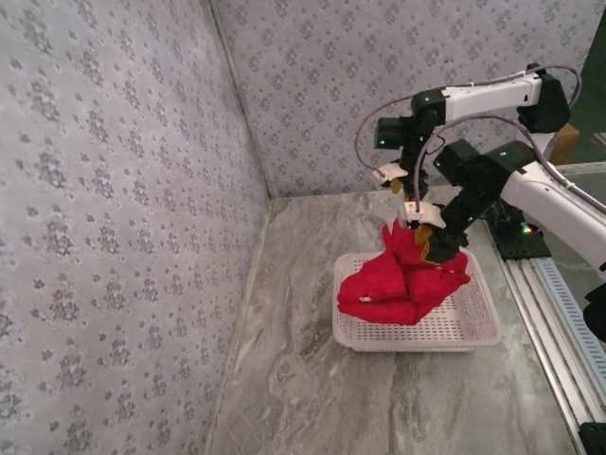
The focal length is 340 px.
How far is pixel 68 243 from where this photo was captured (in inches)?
17.65

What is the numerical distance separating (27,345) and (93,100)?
1.142 ft

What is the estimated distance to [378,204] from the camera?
3.916ft

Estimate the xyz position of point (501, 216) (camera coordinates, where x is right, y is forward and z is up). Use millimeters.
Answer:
(537, 912, 29)

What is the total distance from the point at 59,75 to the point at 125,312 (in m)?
0.354

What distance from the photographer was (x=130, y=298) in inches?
21.82

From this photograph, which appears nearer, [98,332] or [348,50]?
[98,332]

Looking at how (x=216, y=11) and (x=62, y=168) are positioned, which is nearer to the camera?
(x=62, y=168)

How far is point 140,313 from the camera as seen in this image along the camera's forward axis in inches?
22.68

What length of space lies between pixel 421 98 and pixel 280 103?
0.518 m

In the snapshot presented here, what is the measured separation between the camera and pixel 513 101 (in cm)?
70.3

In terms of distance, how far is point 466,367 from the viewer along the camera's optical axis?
0.755m

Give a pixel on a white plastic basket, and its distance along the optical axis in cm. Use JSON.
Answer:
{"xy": [341, 267], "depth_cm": 90.4}

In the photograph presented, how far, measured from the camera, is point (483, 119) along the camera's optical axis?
1093 millimetres

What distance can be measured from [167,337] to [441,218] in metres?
0.567

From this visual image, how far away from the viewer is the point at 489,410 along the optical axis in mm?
687

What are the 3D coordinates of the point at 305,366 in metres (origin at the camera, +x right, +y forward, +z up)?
(0.006, 0.821, -0.338)

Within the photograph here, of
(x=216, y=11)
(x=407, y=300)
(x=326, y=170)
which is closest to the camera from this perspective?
(x=407, y=300)
